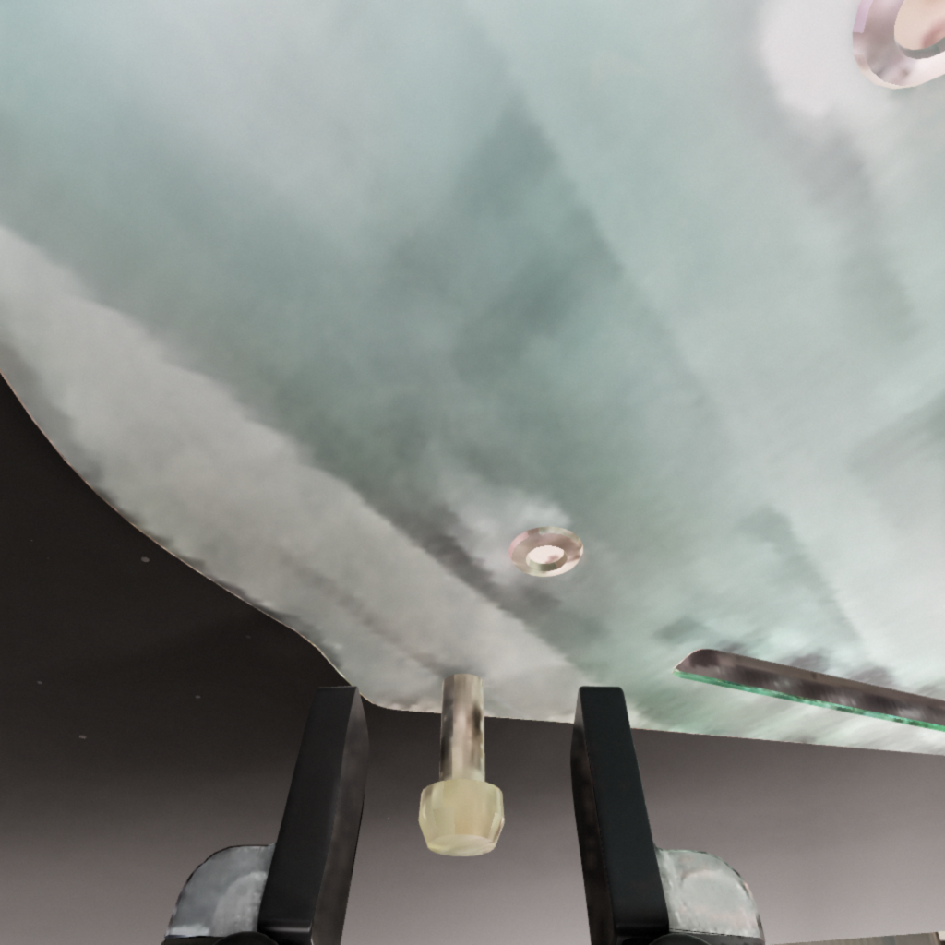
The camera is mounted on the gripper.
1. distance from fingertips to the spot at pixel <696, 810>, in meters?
0.152 m.
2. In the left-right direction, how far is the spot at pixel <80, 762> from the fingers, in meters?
0.117 m to the left.
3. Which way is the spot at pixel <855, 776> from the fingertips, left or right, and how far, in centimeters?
12.1 cm to the right.
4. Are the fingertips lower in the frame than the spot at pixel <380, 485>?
Yes.
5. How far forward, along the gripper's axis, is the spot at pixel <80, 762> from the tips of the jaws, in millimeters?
43 mm.
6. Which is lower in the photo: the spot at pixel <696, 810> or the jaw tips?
The spot at pixel <696, 810>.
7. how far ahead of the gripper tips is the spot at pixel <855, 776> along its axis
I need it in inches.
1.8 in.
